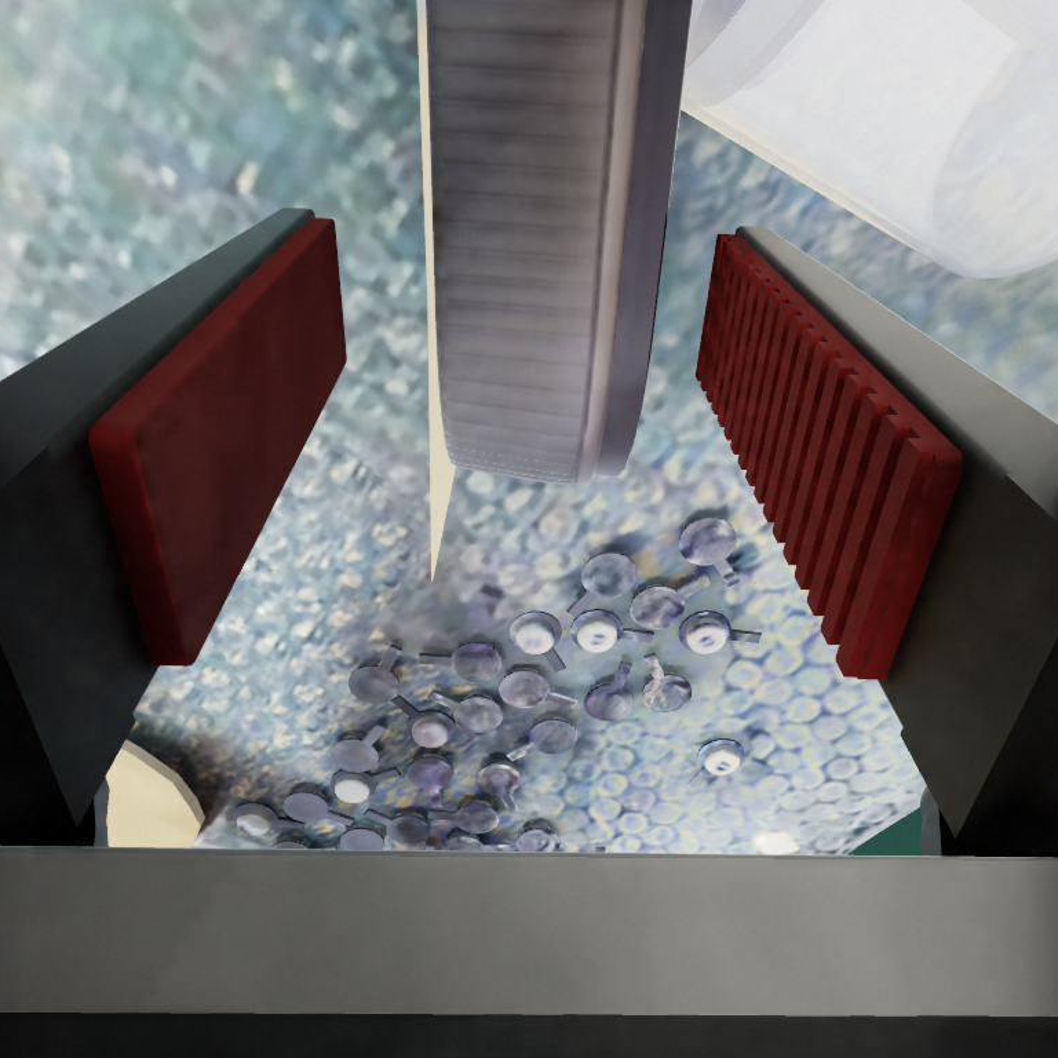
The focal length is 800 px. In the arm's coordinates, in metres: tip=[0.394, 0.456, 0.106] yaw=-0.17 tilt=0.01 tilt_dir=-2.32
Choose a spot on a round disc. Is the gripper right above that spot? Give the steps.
Round disc: at (474, 718)
Spot straight below the gripper: (524, 211)
Error right in the image ≈ -0.011 m
Error up in the image ≈ -0.153 m
Image right, in the arm's axes = (cos(yaw), sin(yaw)) = (cos(-0.17), sin(-0.17)) = (0.986, -0.169)
Image up, in the arm's axes = (-sin(yaw), cos(yaw)) = (0.169, 0.986)
Move = error right × image right + error up × image up = -0.011 × (0.986, -0.169) + (-0.153) × (0.169, 0.986) = (-0.037, -0.149) m
Target = tip + move = (0.394, 0.456) + (-0.037, -0.149) = (0.357, 0.307) m
Length of the move = √((-0.037)² + (-0.149)²) = 0.154 m
Lined up (within 0.02 m)? 0.154 ≥ 0.02, so no
